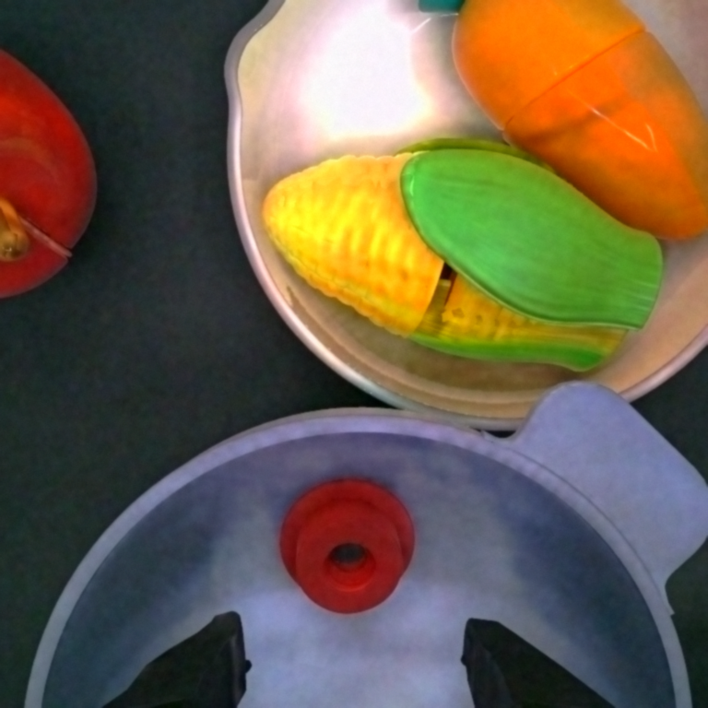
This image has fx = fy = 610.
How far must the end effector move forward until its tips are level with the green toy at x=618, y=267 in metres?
The green toy at x=618, y=267: 0.010 meters.

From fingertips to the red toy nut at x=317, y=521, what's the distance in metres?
That's about 0.028 meters.

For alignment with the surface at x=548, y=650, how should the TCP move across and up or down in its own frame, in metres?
To center the surface at x=548, y=650 on the tool axis, the gripper moves 0.047 meters to the right and 0.018 meters down.

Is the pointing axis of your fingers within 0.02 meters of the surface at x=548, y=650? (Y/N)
N

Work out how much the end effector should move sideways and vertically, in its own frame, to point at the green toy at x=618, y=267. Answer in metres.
It's 0.051 meters to the right and 0.074 meters up.

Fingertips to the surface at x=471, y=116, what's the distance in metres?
About 0.127 meters straight-line.

